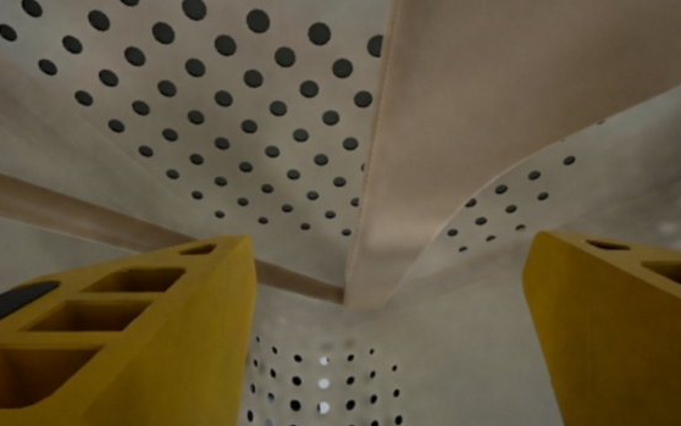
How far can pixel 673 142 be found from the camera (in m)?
0.175

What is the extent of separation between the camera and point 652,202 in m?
0.191

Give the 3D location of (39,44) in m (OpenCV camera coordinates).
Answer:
(-0.100, -0.056, 0.145)

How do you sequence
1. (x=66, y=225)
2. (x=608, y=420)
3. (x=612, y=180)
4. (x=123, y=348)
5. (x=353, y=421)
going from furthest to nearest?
(x=353, y=421)
(x=612, y=180)
(x=66, y=225)
(x=608, y=420)
(x=123, y=348)

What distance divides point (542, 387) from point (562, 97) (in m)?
0.158

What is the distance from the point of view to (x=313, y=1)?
0.137m

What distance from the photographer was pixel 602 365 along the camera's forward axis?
68mm

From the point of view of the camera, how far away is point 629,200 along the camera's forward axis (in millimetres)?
194

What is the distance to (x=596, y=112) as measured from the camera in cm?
5.4

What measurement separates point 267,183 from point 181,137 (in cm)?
3.9

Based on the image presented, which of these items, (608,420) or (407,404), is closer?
(608,420)

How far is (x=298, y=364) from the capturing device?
0.230 metres

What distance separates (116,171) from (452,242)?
0.506ft

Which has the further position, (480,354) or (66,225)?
(480,354)

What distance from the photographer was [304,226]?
0.208 metres

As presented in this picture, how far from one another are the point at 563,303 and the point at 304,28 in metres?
0.112

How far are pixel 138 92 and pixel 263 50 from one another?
0.049 metres

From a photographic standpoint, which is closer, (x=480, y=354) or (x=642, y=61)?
(x=642, y=61)

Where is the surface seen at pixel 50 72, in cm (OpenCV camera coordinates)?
(-10.2, -4.9, 15.3)

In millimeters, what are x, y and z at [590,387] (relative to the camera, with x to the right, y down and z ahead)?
(41, 29, 71)

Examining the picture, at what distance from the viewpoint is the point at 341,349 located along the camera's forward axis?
0.779ft

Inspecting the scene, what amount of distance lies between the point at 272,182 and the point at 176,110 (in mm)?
48

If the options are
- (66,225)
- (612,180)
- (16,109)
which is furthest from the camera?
(612,180)
